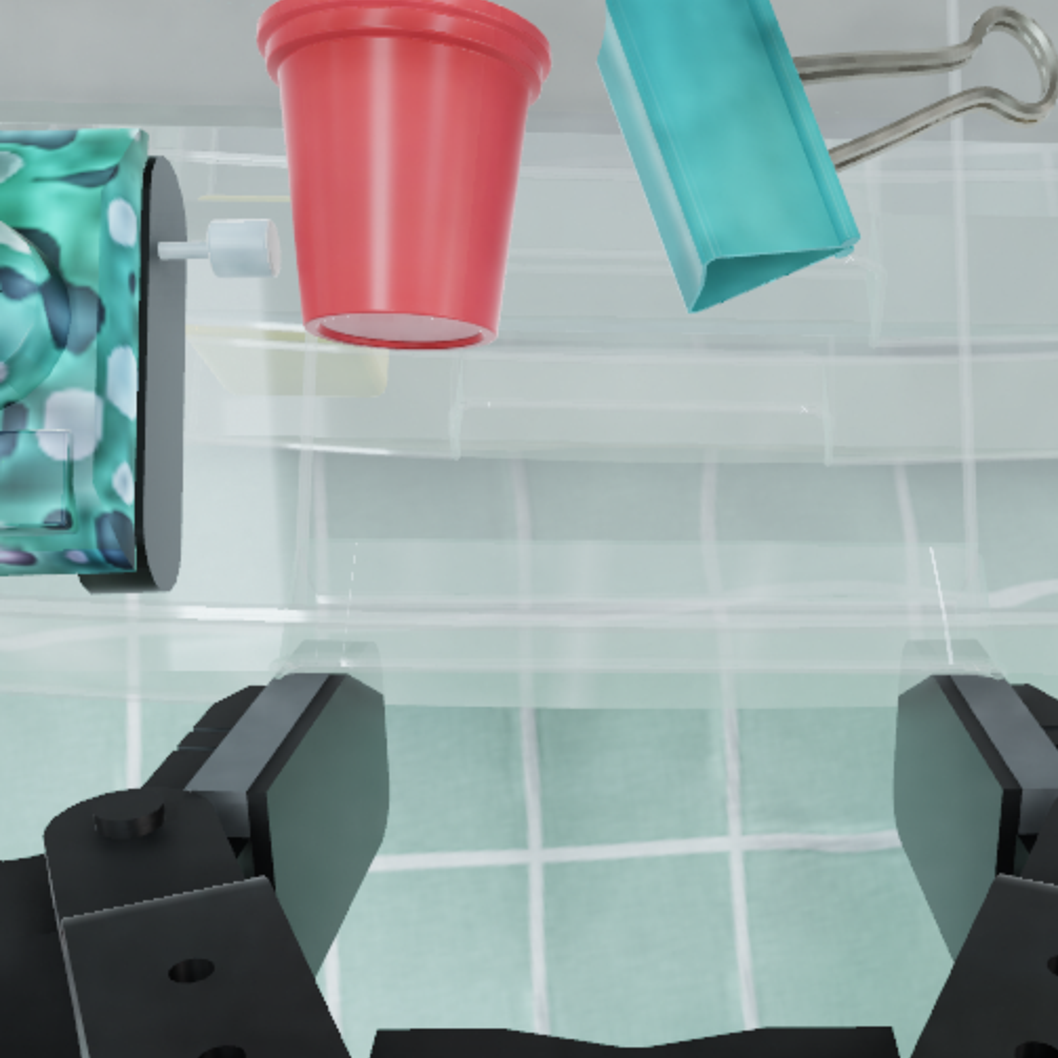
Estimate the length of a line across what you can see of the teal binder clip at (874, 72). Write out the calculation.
Actual size: about 4.9 cm
Opposite edges: (633, 160), (1028, 16)
Size in pixels = sqrt((1028 - 633)^2 + (160 - 16)^2) = 420 px
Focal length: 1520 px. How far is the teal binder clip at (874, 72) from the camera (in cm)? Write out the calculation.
Depth = focal length * actual size / size in pixels = 1520 * 4.9 / 420 = 17.7 cm
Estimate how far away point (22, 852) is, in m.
0.283
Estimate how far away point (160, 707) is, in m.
0.289
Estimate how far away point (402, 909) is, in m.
0.283
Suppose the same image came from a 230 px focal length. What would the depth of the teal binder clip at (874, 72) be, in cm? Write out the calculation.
Depth = focal length * actual size / size in pixels = 230 * 4.9 / 420 = 2.7 cm
